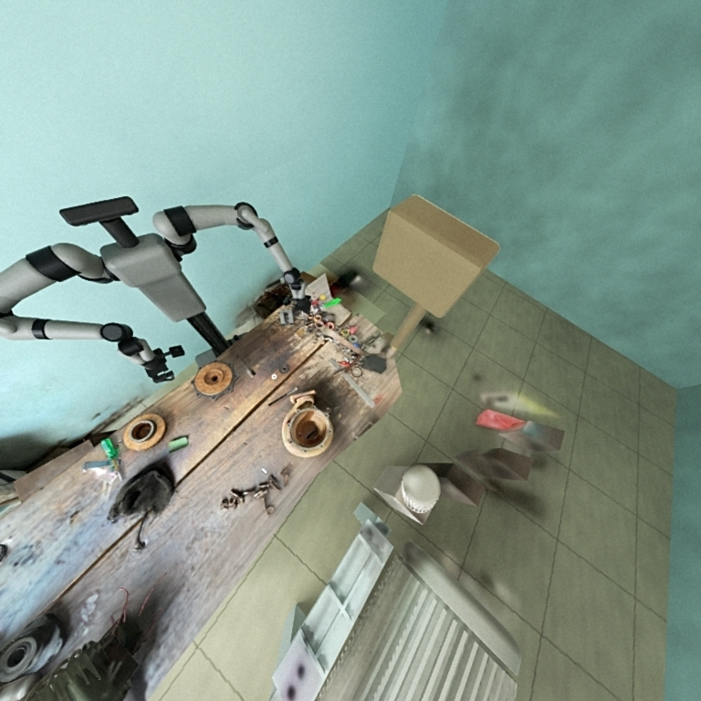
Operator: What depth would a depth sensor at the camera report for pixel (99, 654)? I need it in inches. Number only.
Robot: 23.8
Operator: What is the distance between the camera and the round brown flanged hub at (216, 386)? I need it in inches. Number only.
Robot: 38.5
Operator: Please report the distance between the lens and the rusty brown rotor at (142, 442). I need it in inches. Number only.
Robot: 35.0
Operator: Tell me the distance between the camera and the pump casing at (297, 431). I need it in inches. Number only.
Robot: 38.3
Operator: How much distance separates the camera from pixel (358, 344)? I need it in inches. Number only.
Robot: 49.6
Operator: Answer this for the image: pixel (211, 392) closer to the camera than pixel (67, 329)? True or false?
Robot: False
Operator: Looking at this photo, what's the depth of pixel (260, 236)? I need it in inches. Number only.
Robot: 36.5
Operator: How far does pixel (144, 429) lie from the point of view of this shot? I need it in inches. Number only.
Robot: 36.3
